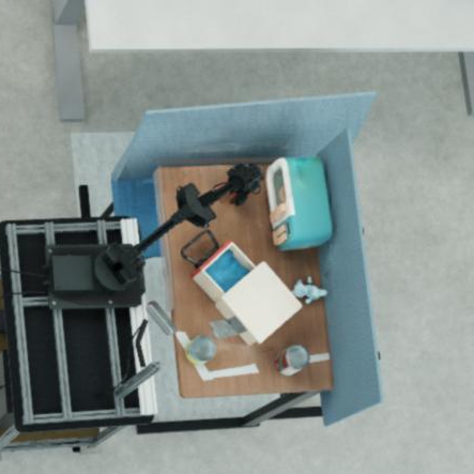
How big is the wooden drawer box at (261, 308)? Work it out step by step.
Real size ~ 14.7 cm
Opposite edges: (238, 282), (278, 328)
Size in the image = sqrt((278 - 238)**2 + (328 - 282)**2) = 61 px
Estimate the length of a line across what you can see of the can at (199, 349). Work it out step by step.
Real size ~ 7.7 cm
Opposite edges: (188, 359), (212, 340)
Size in the image = sqrt((212 - 188)**2 + (359 - 340)**2) = 31 px
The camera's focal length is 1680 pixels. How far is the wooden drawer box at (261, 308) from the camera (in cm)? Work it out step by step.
Distance from the camera = focal length * real size / size in the image = 1680 * 14.7 / 61 = 404.9 cm
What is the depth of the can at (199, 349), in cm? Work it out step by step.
Distance from the camera = focal length * real size / size in the image = 1680 * 7.7 / 31 = 417.3 cm
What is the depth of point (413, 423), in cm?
494.9
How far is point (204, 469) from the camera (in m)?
4.764
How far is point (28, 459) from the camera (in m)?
4.652
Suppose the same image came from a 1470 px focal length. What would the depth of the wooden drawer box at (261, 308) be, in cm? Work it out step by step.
Distance from the camera = focal length * real size / size in the image = 1470 * 14.7 / 61 = 354.2 cm
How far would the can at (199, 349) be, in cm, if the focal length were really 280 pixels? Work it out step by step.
Distance from the camera = focal length * real size / size in the image = 280 * 7.7 / 31 = 69.5 cm
